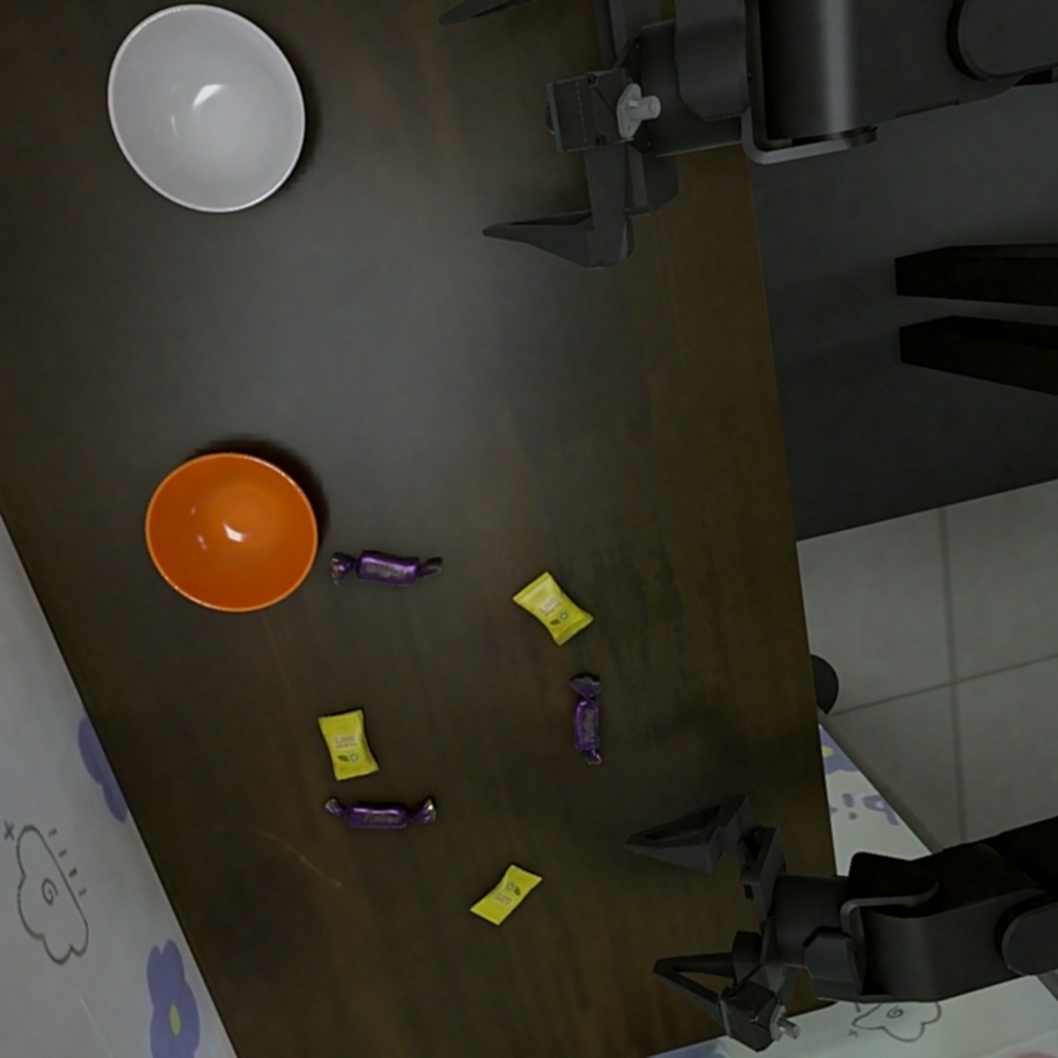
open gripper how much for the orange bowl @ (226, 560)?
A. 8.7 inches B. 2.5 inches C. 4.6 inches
C. 4.6 inches
